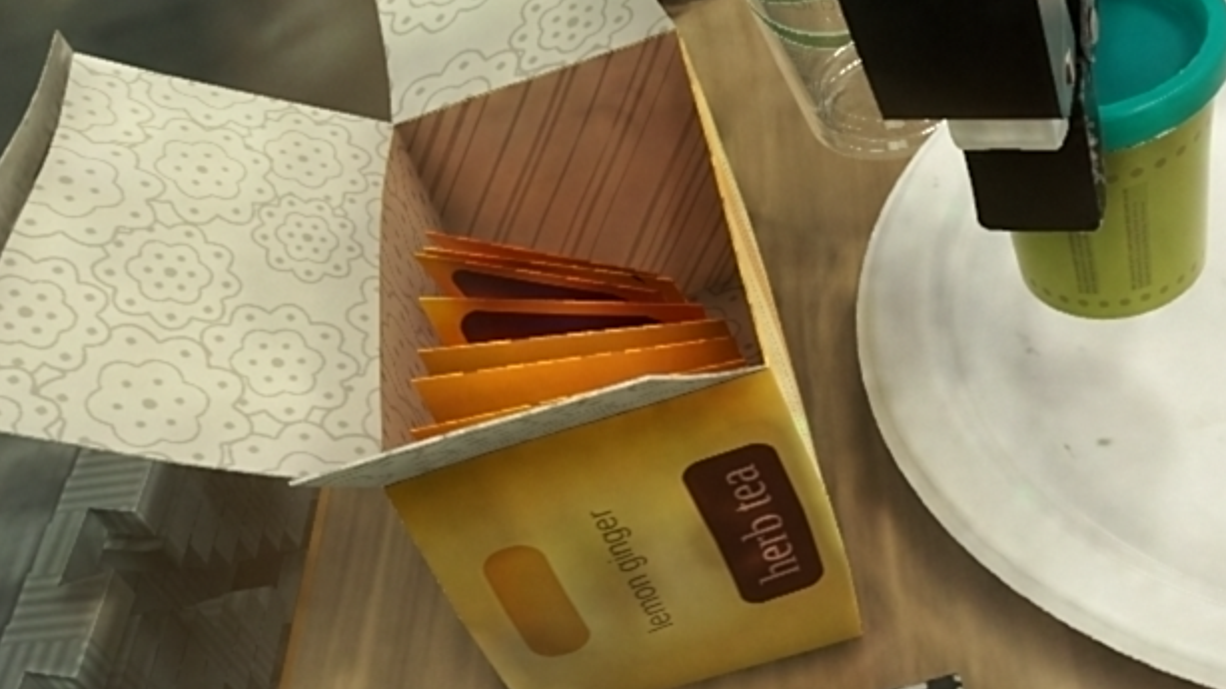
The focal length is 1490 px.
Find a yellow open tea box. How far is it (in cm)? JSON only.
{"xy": [510, 108], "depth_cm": 33.4}
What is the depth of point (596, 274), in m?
0.296
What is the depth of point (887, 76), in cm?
20.7
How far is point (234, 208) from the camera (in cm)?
29.0
